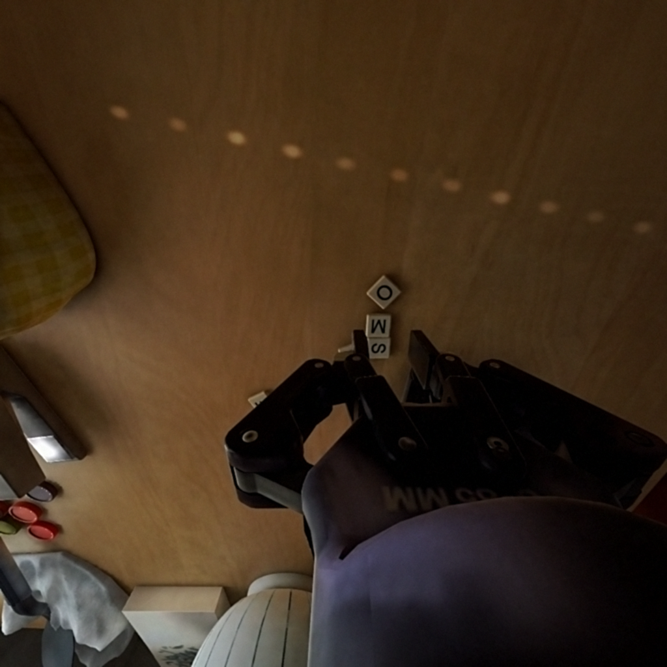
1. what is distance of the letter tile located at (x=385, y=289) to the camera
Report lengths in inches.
I'd estimate 7.3 in.
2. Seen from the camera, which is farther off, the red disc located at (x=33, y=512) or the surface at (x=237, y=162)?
The red disc located at (x=33, y=512) is deeper.
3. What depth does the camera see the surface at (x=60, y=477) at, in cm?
Looks like 27.8 cm.
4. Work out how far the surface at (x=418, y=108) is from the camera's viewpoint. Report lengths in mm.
About 147 mm from the camera.
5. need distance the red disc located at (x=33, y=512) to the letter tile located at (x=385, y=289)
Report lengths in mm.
I get 463 mm.
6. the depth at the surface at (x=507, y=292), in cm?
Around 19.0 cm.
